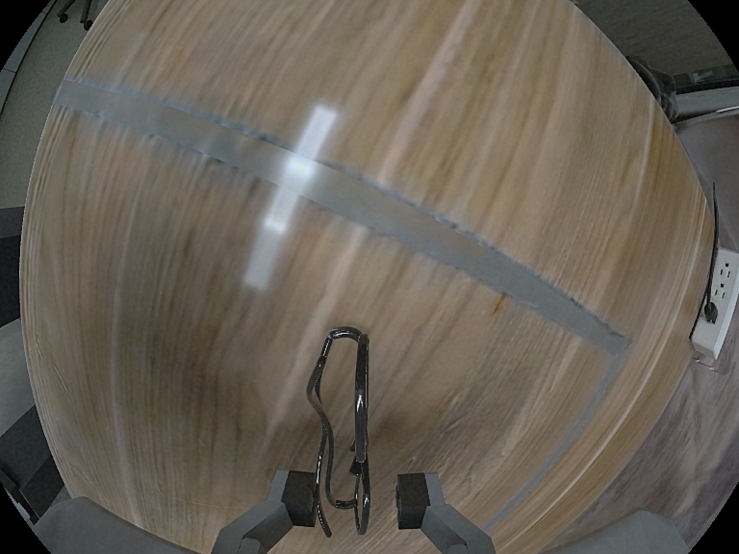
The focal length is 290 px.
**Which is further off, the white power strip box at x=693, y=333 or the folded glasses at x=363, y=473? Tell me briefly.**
The white power strip box.

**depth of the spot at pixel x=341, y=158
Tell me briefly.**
The camera is 0.118 metres from the spot at pixel x=341, y=158.

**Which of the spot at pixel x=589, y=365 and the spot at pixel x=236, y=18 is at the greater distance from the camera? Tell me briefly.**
The more distant is the spot at pixel x=589, y=365.

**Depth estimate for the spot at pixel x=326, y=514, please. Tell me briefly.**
Roughly 0.169 metres.

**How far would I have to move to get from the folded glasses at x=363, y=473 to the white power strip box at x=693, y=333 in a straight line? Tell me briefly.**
Best guess: 0.437 metres.

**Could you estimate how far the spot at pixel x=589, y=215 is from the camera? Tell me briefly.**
Somewhere near 0.142 metres.

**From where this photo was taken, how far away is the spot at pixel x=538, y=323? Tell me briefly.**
Looks like 0.152 metres.

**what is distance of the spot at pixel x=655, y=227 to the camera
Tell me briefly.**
About 0.156 metres.

